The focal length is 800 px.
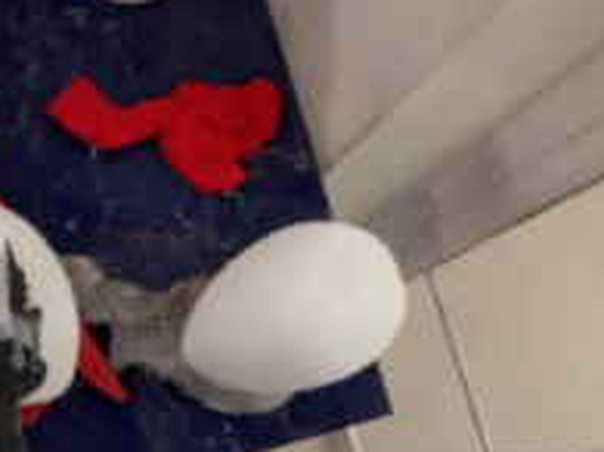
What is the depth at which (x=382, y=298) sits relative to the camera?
0.75 m

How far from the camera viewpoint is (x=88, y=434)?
87.2cm

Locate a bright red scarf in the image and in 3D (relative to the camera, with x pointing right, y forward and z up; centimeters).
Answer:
[233, 122], at (-9.0, 102.9, 13.0)

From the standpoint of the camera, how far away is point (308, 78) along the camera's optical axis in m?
1.14

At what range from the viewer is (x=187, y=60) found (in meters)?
1.08

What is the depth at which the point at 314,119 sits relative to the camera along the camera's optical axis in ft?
3.74

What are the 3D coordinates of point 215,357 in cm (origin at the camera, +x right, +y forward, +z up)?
(-8.7, 77.4, -13.0)

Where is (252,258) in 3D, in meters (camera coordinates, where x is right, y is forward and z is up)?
(-0.049, 0.760, -0.032)

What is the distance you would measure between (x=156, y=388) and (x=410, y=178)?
1.876 feet

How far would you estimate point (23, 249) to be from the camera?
64.6 centimetres

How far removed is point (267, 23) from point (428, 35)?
326mm

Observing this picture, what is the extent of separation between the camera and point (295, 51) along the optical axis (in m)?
1.16

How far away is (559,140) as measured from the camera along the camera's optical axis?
107.4 centimetres
